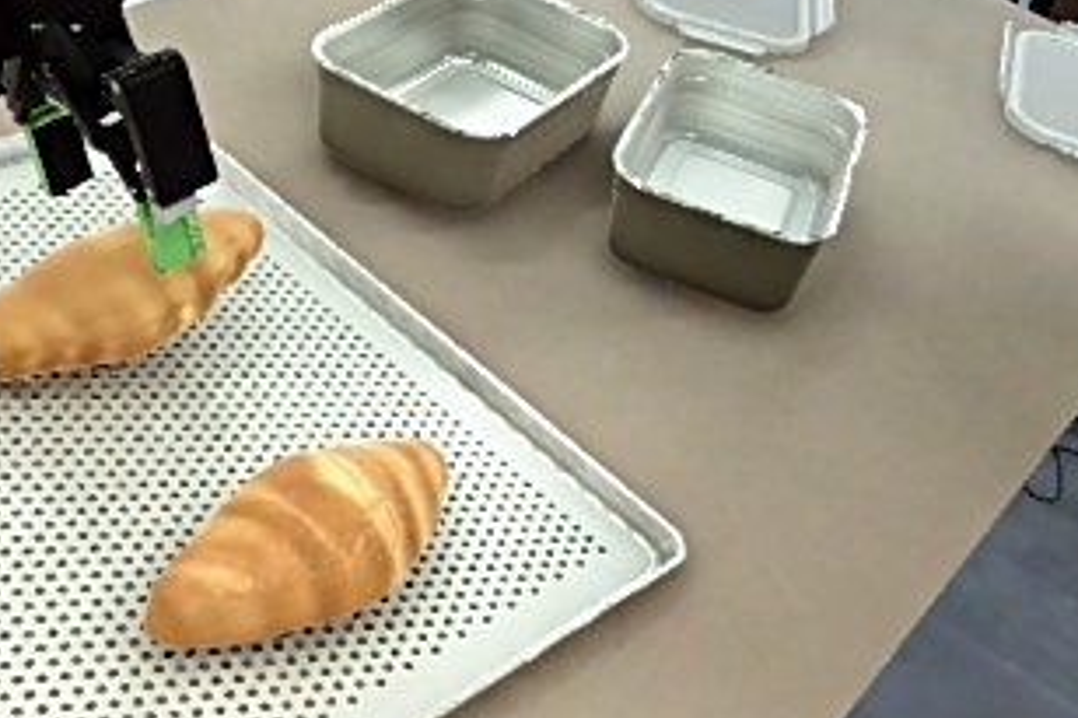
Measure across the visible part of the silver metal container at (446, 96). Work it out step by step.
True span: about 15.6 cm
Edge pixels: (336, 26), (577, 140)
Span in pixels = sqrt((577 - 336)^2 + (140 - 26)^2) = 267 px
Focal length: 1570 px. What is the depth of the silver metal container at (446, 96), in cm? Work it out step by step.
Depth = focal length * true span / span in pixels = 1570 * 15.6 / 267 = 91.7 cm
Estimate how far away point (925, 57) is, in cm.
121.4
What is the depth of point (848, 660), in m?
0.686
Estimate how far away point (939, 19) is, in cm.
128.2
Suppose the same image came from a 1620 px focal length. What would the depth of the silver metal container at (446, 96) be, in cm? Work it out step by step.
Depth = focal length * true span / span in pixels = 1620 * 15.6 / 267 = 94.7 cm
